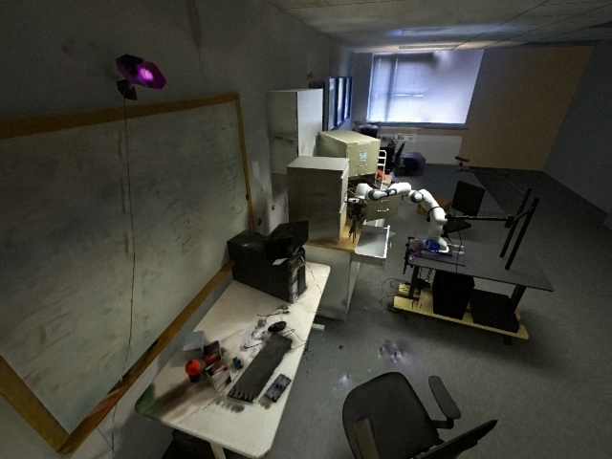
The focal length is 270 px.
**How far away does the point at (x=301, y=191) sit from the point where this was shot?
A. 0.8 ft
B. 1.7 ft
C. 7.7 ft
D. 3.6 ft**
C. 7.7 ft

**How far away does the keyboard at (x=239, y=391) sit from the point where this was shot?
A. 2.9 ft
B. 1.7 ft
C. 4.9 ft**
C. 4.9 ft

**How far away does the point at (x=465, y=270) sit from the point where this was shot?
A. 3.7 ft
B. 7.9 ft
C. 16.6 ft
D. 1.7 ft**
B. 7.9 ft

